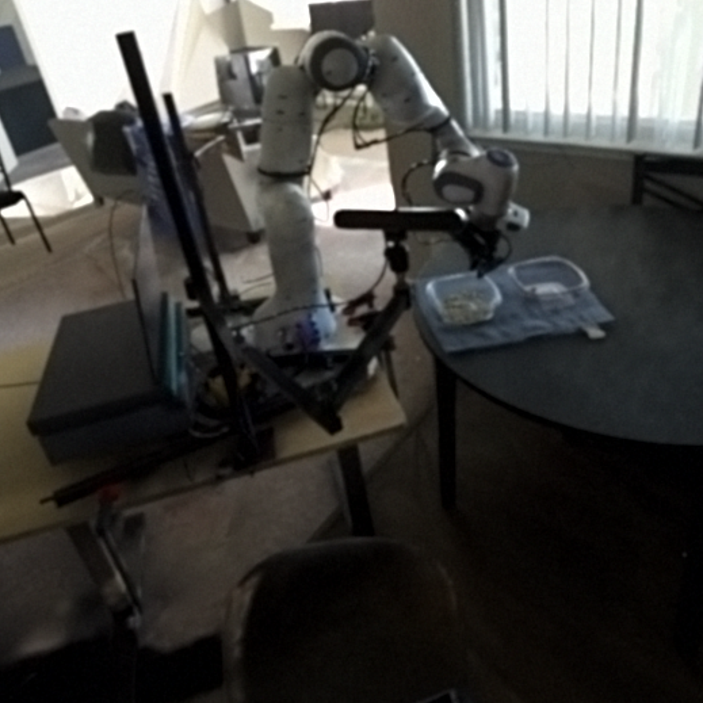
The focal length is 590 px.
depth to the clear plastic container at pixel 550,294: 1.47 m
the dark grey box at pixel 130,355 depth from viewpoint: 1.33 m
farther of the chair at pixel 396,695 and pixel 446,554: pixel 446,554
depth to pixel 249,359: 0.79 m
the clear plastic container at pixel 550,294 distance from the chair at pixel 396,695: 0.90 m
nearer to lens (pixel 362,580 / pixel 574,587): pixel 362,580
pixel 33,477 compared to pixel 348,274, nearer: pixel 33,477
viewer distance to pixel 503,420: 2.29 m
